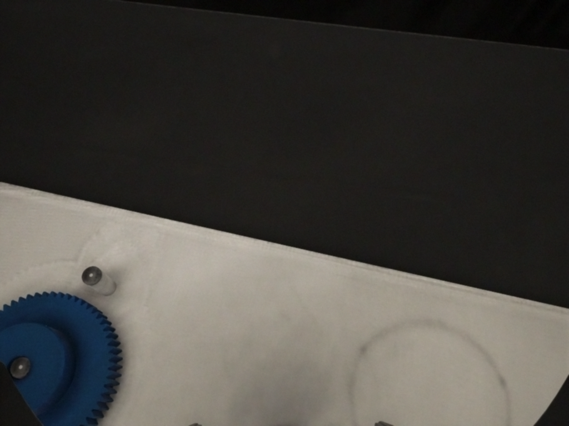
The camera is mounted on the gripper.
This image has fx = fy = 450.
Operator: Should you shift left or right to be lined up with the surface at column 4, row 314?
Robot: Left
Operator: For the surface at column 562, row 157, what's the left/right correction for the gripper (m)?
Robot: Right 0.142 m
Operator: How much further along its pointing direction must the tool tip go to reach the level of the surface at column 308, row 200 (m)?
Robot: ~0.097 m
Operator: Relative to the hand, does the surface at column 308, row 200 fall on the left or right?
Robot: Right
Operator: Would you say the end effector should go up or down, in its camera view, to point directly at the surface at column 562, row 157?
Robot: Up
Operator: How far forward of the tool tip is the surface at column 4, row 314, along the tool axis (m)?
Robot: ~0.042 m
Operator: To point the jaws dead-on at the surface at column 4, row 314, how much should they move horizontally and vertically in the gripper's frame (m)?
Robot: Left 0.115 m; up 0.018 m
